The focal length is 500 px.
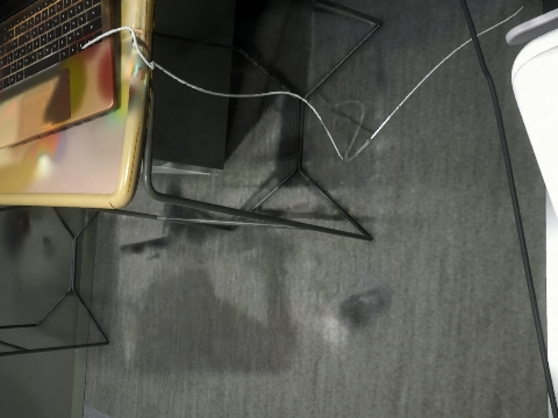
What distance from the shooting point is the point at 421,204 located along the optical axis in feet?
3.90

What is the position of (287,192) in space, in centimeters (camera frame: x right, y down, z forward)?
(2.4, -4.7, 140.3)

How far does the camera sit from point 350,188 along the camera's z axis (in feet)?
4.25

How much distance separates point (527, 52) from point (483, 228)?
0.86 meters

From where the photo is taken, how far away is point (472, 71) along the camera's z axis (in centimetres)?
113.3

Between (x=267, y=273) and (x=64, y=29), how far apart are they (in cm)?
87.7

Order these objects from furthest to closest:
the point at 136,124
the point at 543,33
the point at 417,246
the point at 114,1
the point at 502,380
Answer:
the point at 417,246 > the point at 502,380 > the point at 114,1 > the point at 136,124 > the point at 543,33

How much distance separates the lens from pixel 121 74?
0.67m

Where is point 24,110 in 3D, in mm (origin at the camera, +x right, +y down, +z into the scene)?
(-388, -150, 775)

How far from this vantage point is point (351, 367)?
4.177 feet

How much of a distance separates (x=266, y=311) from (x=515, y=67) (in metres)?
1.19

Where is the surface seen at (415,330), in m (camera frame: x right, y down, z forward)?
(0.323, 0.287, 1.184)

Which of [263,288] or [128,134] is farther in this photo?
[263,288]

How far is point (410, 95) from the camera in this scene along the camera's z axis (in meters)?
1.21

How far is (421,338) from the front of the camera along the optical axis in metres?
1.18

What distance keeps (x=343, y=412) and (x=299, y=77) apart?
901 millimetres

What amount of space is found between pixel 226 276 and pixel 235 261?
59 mm

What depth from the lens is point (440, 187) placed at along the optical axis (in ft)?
3.82

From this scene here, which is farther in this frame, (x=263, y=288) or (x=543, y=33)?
(x=263, y=288)

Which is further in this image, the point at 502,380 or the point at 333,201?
the point at 333,201

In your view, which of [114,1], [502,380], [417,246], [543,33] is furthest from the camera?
[417,246]

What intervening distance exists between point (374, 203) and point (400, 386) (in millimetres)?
444

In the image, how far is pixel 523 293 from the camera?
3.464 feet
